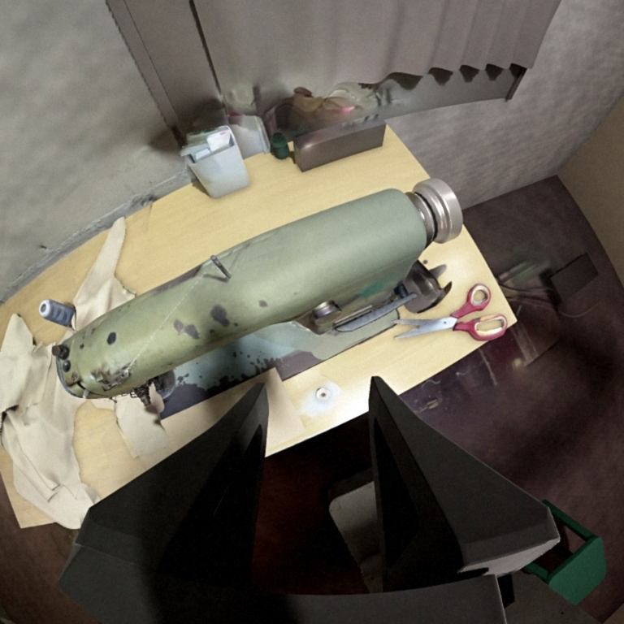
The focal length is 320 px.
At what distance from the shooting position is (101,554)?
0.107 ft

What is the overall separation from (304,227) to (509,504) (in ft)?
1.023

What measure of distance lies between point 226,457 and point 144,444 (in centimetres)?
53.7

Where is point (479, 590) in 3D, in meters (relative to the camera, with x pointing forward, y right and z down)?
(0.029, 0.024, 0.039)

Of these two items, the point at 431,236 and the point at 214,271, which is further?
the point at 431,236

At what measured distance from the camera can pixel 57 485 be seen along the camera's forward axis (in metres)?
0.426

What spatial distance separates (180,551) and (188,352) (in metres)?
0.305

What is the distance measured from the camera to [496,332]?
0.501 m

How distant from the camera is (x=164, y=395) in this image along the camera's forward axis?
1.657 feet

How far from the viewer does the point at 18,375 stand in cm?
45.9

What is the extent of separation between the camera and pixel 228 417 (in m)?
0.082

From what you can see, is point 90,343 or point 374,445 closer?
point 374,445

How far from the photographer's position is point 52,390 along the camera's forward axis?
49.2 centimetres

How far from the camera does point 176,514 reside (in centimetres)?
4.4

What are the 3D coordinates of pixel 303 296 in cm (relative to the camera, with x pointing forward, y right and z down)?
(32.9, -0.9, -1.6)

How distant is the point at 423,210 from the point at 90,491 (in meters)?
0.741

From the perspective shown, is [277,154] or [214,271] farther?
[277,154]
